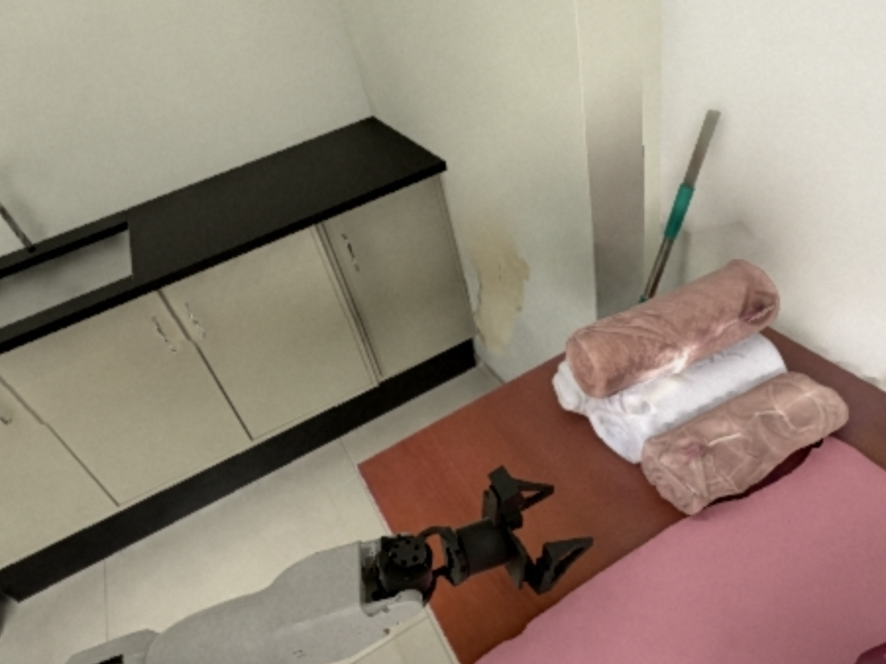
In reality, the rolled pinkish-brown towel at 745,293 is 4.7 in wide.
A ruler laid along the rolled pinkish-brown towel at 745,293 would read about 13.4 in.
